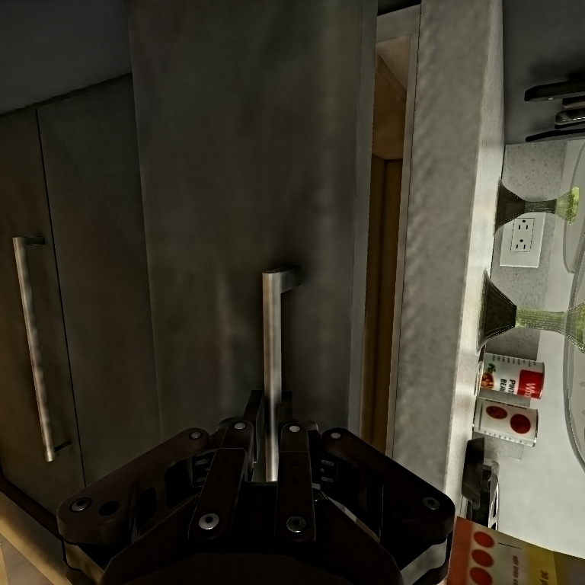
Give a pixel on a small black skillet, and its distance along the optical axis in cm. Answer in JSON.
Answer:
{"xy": [475, 481], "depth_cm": 48.9}

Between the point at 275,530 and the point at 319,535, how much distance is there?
0.57 inches

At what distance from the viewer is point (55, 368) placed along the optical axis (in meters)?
0.549

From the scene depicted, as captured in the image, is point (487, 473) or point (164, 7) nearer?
point (164, 7)

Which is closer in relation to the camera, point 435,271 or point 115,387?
point 435,271

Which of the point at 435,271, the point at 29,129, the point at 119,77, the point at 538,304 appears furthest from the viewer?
the point at 538,304

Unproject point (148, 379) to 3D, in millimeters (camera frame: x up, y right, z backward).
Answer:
(-106, -176, -436)

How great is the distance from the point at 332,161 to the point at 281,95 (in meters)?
0.046

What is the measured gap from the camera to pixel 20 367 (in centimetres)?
61.2

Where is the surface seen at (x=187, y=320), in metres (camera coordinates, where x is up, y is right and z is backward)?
(-0.020, -0.075, -0.254)

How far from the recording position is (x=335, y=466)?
15.2 centimetres

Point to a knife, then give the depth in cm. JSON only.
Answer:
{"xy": [551, 88], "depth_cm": 37.7}

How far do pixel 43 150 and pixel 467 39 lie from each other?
499mm

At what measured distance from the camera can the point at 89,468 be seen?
1.804 feet

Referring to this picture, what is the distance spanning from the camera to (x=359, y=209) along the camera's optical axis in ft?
0.605

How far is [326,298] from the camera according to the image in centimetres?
19.5

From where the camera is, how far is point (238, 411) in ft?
0.799

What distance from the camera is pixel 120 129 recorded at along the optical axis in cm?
38.4

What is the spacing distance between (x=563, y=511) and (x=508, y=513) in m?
0.113
